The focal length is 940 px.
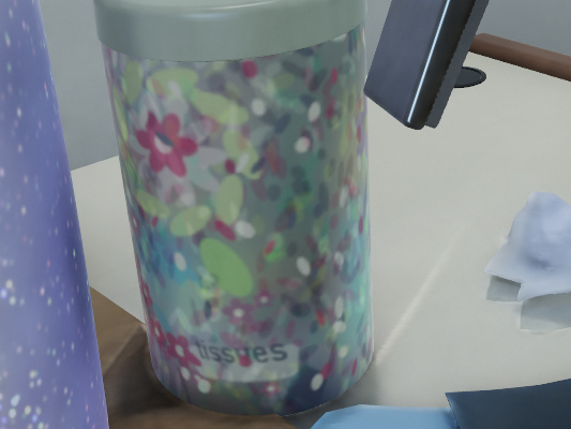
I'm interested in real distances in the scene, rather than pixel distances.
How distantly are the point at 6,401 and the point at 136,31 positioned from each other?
121 millimetres

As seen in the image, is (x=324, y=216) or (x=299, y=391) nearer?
(x=324, y=216)

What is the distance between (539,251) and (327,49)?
0.19 m

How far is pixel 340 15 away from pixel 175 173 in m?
0.08

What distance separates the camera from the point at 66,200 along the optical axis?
0.28 meters

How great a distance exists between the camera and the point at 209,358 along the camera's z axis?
35.4 centimetres

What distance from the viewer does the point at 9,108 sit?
247 mm

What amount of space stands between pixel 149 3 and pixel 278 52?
4.4 centimetres

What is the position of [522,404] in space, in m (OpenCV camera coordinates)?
(0.088, 0.070, 0.351)

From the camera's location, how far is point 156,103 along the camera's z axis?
31.0cm

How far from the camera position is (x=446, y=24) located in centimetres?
13.7

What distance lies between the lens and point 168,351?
0.37 m

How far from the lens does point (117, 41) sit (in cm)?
30.9

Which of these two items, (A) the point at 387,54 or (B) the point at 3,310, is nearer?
(A) the point at 387,54

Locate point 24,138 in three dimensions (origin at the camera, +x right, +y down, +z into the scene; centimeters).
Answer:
(-7.1, -2.0, 25.4)

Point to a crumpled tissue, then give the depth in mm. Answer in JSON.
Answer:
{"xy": [549, 245], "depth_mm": 441}

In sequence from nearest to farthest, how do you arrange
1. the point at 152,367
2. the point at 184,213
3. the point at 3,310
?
the point at 3,310 → the point at 184,213 → the point at 152,367

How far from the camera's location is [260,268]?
0.33 meters

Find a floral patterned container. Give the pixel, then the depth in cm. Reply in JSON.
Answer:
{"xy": [233, 211], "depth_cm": 32.1}
